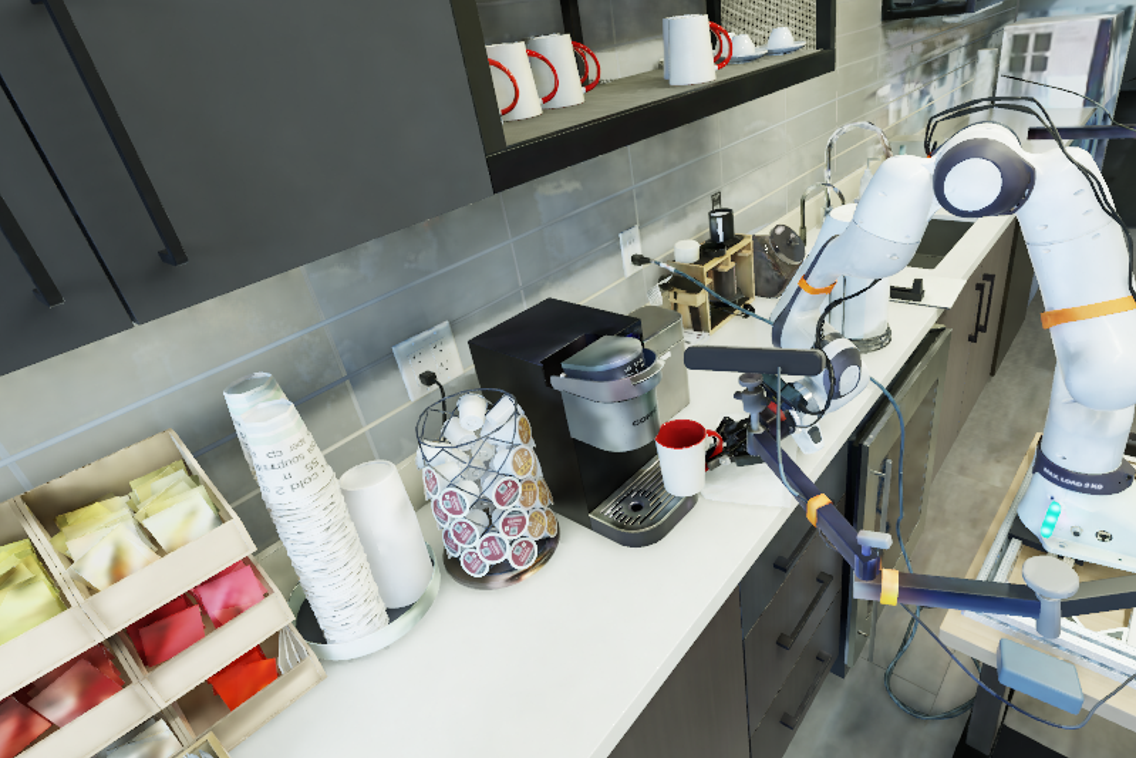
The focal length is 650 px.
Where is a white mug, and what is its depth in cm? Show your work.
Location: (683, 460)
Edge pixels: (665, 488), (699, 423)
Apparent size = √((699 − 665)² + (488 − 423)²) = 73 px
Actual size ≈ 13.1 cm
Distance = focal length × actual size / apparent size = 650 × 13.1 / 73 = 116.6 cm
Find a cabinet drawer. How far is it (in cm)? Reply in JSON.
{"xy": [796, 684], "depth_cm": 148.3}
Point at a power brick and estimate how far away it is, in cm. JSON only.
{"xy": [1017, 667], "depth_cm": 89.7}
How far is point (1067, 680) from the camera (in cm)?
87.3
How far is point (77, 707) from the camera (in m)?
0.738
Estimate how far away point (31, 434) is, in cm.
78.8
